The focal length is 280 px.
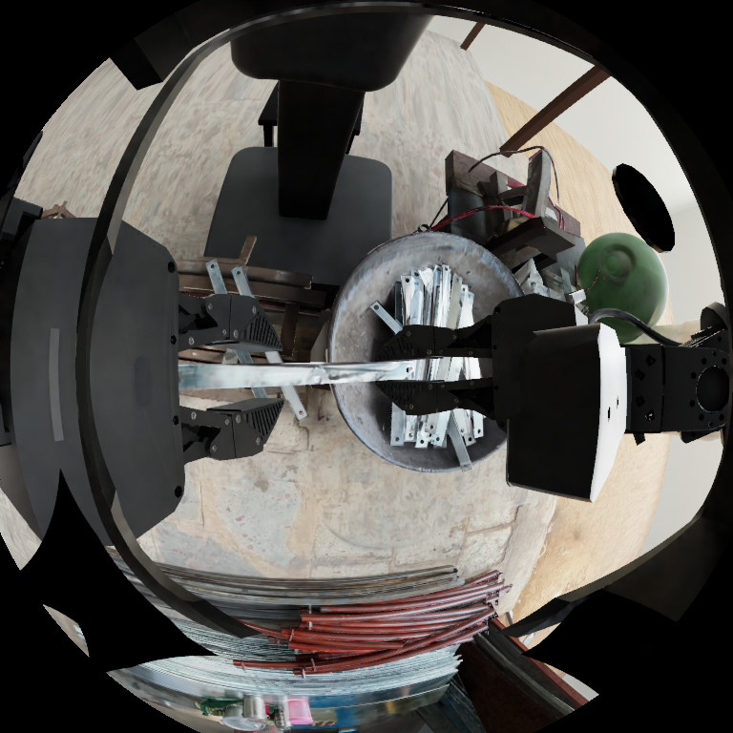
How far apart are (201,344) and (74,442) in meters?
0.076

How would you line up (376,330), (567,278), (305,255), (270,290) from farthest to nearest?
(305,255) > (567,278) > (376,330) > (270,290)

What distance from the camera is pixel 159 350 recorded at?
6.4 cm

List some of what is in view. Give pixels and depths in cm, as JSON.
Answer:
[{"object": "loose strip", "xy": [264, 374], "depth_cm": 20.8}, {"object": "reddish-brown rods", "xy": [330, 634], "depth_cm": 85.4}]

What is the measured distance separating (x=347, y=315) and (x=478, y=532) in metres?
1.472

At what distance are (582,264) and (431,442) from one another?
1.753 feet

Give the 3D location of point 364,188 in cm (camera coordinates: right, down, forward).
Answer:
(-0.8, -59.1, 79.1)

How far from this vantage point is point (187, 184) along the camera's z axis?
2.997 feet

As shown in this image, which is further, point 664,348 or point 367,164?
point 367,164

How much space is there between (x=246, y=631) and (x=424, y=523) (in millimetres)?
1404

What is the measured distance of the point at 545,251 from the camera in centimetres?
37.6

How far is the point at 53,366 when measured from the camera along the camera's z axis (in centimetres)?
2.9

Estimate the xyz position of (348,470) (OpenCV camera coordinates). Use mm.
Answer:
(-73, 425, 1084)

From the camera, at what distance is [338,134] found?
405 millimetres

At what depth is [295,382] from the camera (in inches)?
8.74

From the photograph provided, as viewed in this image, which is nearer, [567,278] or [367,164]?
[567,278]

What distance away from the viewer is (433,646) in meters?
0.891

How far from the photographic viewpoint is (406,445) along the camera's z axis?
0.376 meters
